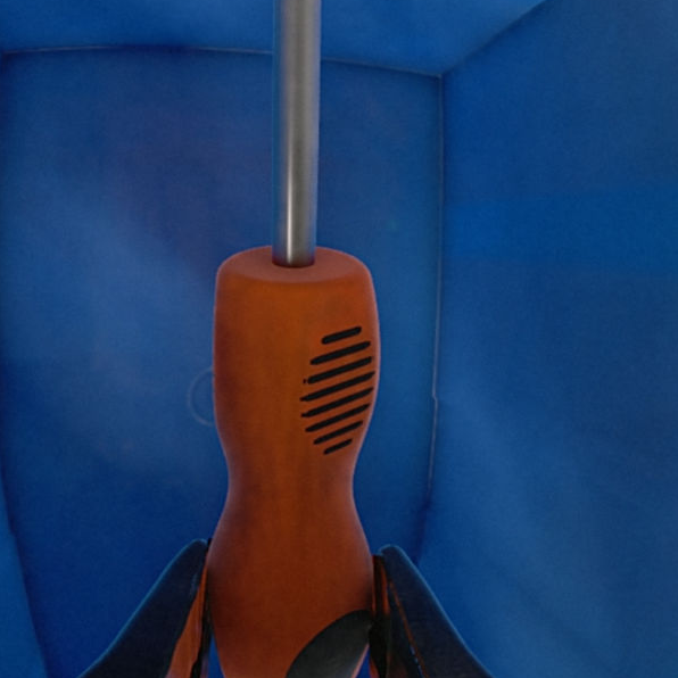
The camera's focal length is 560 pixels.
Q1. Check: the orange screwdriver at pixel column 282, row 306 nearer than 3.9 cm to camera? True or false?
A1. false

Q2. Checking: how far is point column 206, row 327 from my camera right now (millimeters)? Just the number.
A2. 141

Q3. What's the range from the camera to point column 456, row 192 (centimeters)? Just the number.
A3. 14.7

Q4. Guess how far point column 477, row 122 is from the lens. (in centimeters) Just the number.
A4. 13.5

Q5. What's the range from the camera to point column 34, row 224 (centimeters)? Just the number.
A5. 12.4

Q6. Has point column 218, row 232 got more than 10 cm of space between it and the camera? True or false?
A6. true

